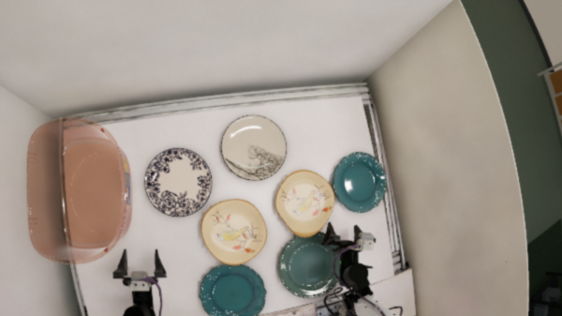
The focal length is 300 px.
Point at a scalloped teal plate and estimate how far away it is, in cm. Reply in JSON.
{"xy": [354, 188], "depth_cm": 101.2}
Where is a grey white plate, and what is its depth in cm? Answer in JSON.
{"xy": [252, 143], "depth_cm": 97.5}
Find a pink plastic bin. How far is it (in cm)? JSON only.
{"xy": [87, 212], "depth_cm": 80.8}
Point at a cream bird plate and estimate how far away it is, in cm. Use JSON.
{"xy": [229, 242], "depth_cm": 88.1}
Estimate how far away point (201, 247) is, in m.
0.871
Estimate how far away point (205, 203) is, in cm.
90.5
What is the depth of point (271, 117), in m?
1.016
